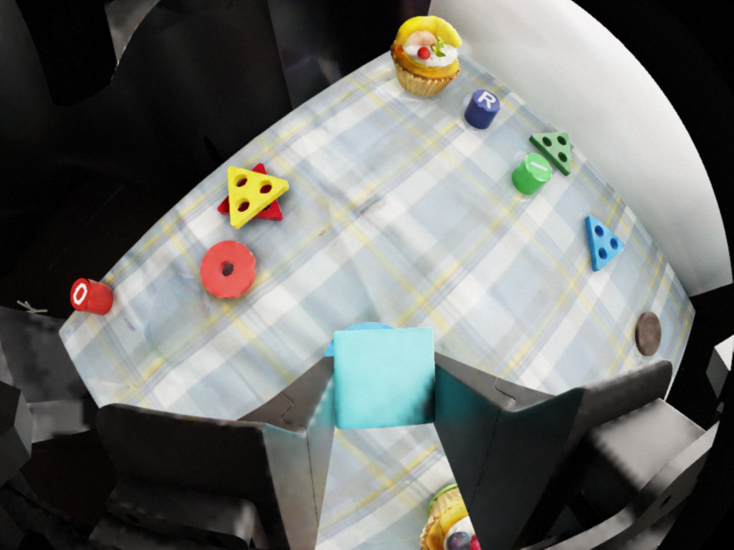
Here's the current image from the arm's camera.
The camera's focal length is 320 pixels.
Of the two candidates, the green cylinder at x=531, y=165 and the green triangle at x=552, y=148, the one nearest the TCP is the green cylinder.
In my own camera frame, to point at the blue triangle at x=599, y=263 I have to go up.
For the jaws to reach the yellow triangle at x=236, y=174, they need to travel 9.4cm left, 8.2cm up and 14.9cm forward.
